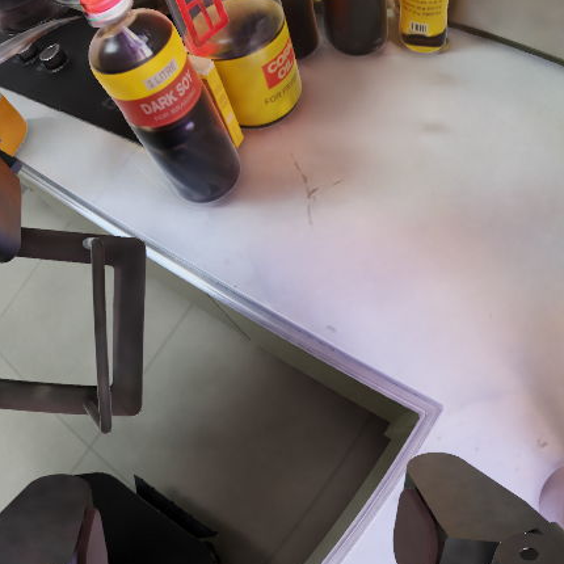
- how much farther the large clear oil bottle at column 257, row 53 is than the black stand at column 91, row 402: 14 cm
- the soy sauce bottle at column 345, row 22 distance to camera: 48 cm
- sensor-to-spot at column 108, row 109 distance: 57 cm
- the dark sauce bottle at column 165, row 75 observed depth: 32 cm
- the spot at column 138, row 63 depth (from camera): 30 cm
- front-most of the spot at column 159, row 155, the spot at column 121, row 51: the spot at column 121, row 51
